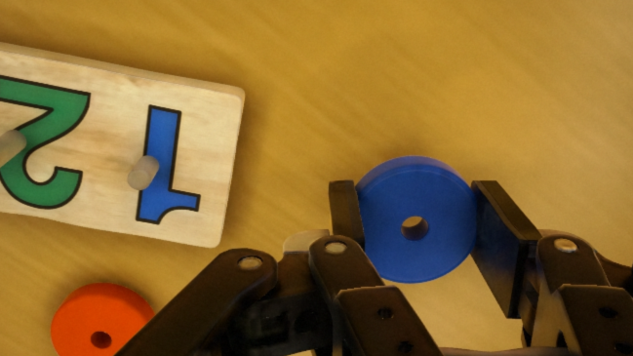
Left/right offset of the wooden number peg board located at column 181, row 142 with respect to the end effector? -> 3 inches left
